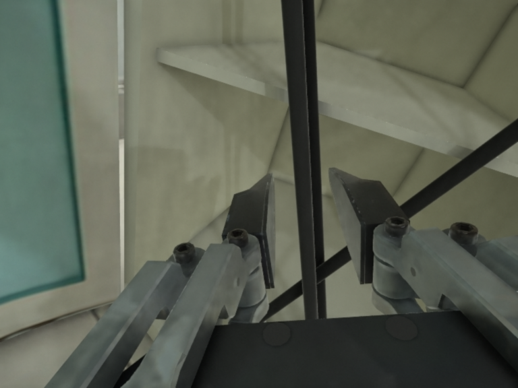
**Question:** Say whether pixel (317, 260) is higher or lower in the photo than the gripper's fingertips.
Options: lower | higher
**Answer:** lower

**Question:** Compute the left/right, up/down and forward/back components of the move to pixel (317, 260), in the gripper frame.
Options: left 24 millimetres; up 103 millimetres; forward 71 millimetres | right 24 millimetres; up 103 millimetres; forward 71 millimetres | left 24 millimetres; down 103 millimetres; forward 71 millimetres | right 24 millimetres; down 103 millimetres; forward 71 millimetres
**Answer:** right 24 millimetres; down 103 millimetres; forward 71 millimetres

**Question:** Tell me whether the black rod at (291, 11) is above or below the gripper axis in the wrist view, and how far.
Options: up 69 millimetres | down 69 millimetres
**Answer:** up 69 millimetres

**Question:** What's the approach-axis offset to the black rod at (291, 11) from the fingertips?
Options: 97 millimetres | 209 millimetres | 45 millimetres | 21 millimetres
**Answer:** 45 millimetres

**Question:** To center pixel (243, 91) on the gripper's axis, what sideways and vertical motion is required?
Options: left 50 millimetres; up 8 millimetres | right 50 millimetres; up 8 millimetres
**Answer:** left 50 millimetres; up 8 millimetres

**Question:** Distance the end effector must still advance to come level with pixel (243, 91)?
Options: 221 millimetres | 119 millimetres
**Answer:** 221 millimetres

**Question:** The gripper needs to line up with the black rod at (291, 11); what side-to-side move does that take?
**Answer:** Left 6 millimetres.

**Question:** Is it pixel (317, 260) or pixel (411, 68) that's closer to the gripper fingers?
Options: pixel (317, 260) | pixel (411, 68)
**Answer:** pixel (317, 260)

